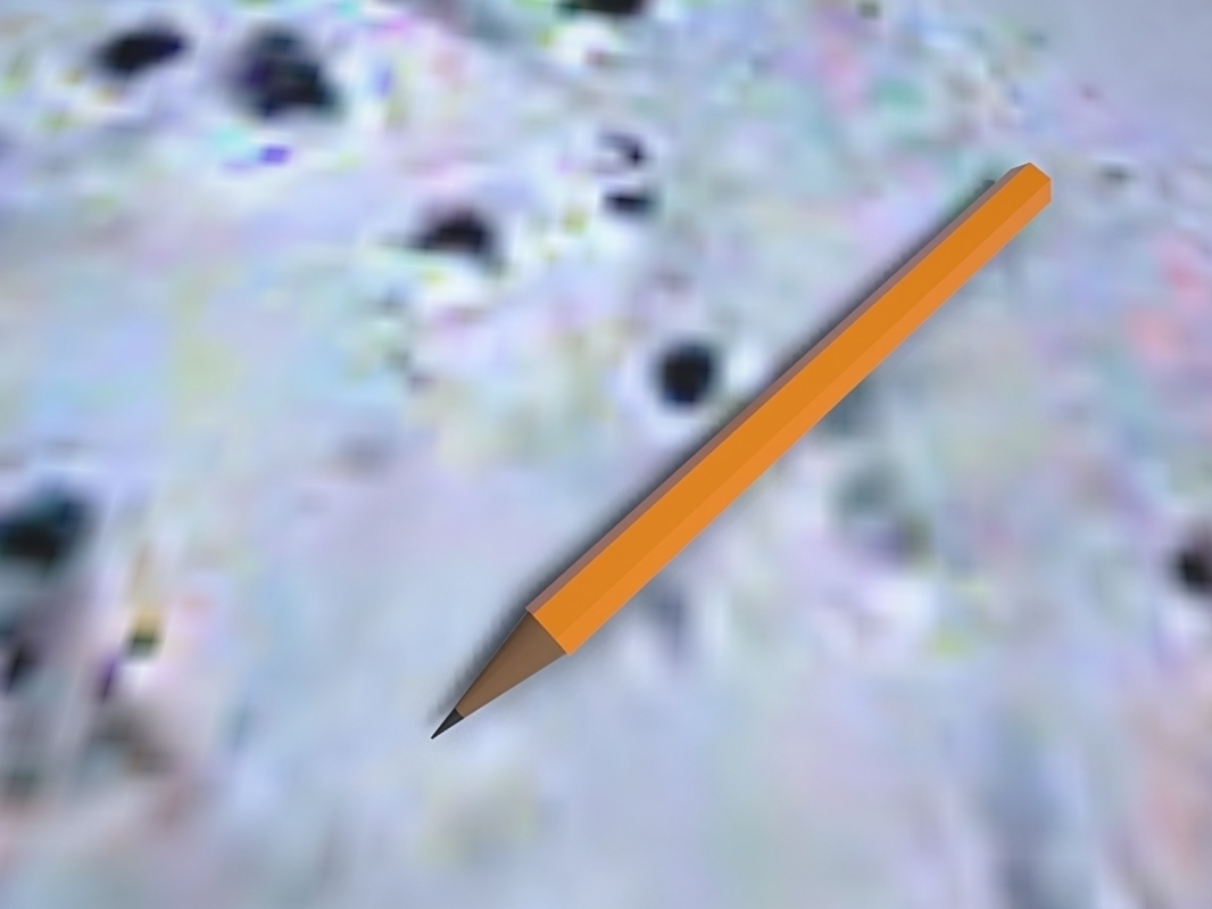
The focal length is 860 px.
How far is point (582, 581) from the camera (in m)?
0.100
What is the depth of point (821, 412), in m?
0.113
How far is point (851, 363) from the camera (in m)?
0.113
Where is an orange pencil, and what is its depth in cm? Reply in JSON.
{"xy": [598, 581], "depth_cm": 10.0}
